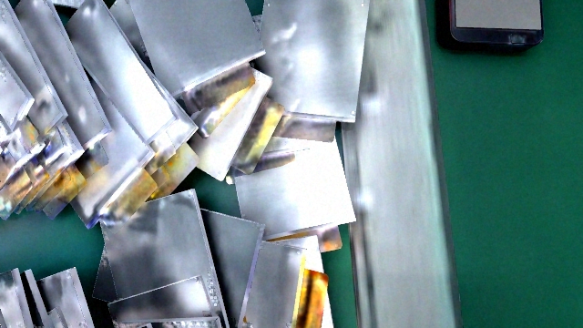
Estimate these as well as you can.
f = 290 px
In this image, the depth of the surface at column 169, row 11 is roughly one hundred thirty-one millimetres.
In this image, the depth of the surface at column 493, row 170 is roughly one hundred forty-nine millimetres.
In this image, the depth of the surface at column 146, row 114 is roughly one hundred twenty-one millimetres.
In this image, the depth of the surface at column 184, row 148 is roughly one hundred twenty-one millimetres.
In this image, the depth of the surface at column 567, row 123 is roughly one hundred fifty-two millimetres.
